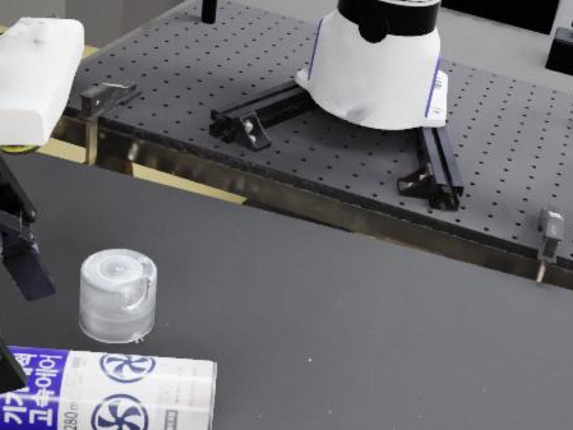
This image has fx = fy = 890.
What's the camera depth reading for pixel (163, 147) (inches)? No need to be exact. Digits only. 38
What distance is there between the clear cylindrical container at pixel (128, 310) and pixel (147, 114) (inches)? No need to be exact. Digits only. 15
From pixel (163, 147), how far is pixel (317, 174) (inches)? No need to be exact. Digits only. 7
